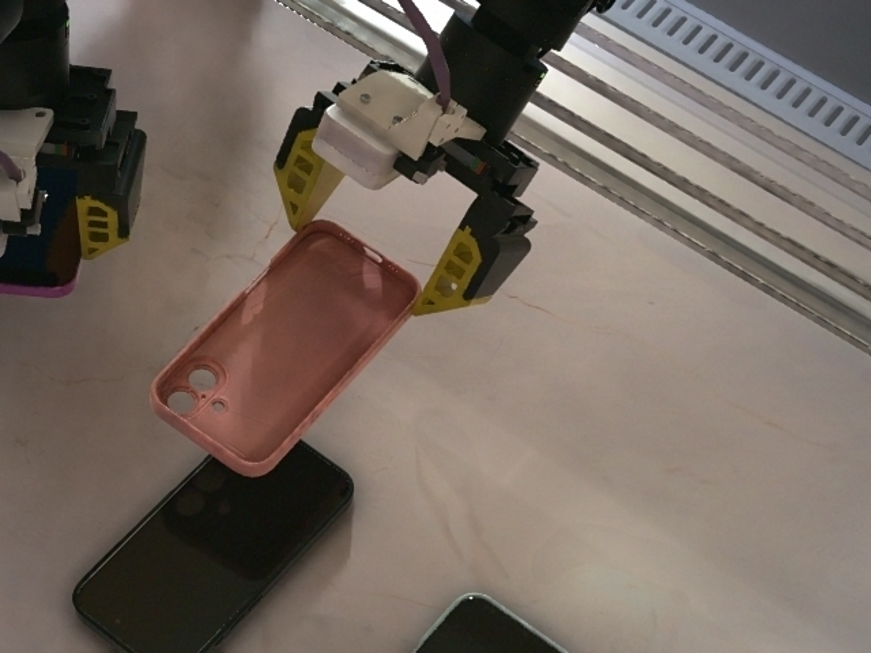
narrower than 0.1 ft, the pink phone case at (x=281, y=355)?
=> No
